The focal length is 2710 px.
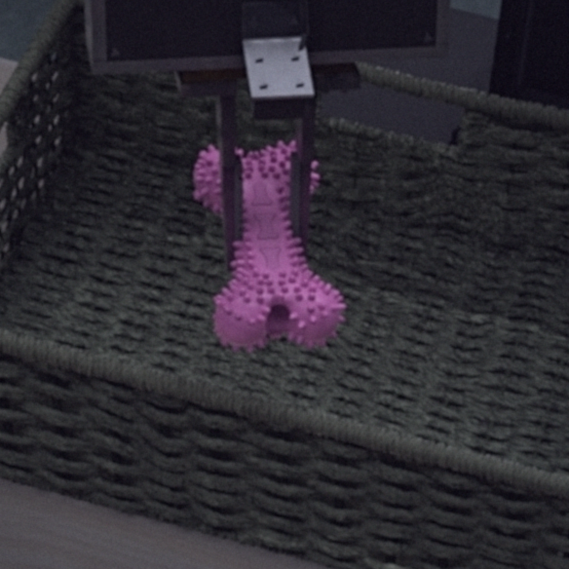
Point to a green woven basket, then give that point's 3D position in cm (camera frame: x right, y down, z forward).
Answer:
[536, 159], at (13.5, -6.7, 145.6)

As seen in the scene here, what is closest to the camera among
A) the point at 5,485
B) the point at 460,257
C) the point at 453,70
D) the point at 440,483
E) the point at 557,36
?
the point at 440,483

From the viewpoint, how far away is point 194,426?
130.3 centimetres

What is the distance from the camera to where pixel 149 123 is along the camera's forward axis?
152.9 cm

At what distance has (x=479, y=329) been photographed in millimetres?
1469

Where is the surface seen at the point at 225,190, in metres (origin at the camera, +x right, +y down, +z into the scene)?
(-0.027, -0.043, 1.249)

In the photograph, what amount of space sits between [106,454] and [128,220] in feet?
0.670

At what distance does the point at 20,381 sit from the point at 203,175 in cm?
13.6

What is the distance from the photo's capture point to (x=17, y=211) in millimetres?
1491

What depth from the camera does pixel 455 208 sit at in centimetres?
150.0

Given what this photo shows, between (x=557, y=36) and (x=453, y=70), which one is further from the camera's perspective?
(x=453, y=70)

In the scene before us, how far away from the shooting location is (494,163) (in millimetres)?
1468

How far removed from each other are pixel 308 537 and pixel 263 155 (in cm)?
19.4

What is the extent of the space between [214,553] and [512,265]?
0.858 ft

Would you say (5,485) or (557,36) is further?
(557,36)

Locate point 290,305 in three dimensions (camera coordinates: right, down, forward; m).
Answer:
(0.003, 0.010, 1.234)

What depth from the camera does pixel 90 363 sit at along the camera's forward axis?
1.284 metres

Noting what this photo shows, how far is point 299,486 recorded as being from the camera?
1319 mm
